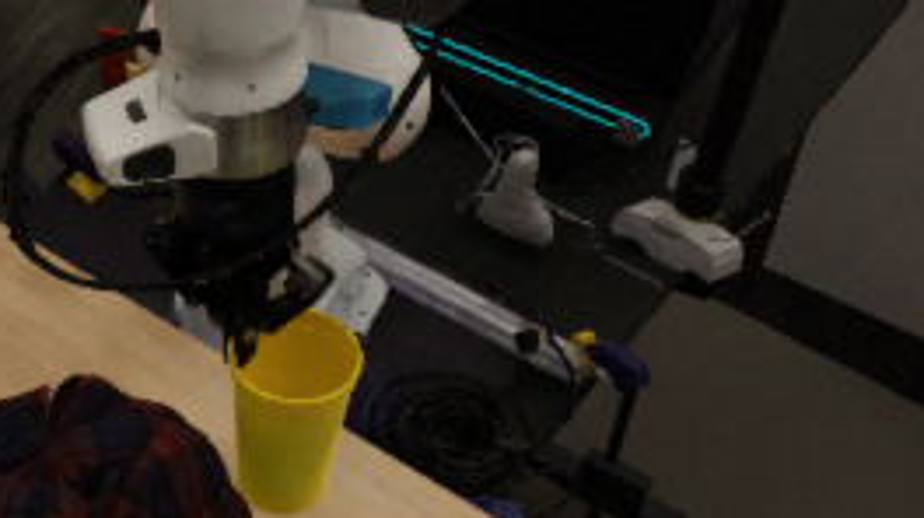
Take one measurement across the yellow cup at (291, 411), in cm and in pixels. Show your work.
Actual size ~ 7.3 cm
Endpoints: (234, 417), (346, 407)
Size in pixels = sqrt((346 - 234)**2 + (417 - 407)**2) = 112 px
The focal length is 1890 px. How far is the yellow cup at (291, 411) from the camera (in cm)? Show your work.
Depth = focal length * actual size / size in pixels = 1890 * 7.3 / 112 = 123.2 cm
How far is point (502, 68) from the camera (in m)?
2.044
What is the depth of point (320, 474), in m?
1.260
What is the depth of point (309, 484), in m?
1.260
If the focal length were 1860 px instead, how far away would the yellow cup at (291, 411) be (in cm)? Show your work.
Depth = focal length * actual size / size in pixels = 1860 * 7.3 / 112 = 121.2 cm
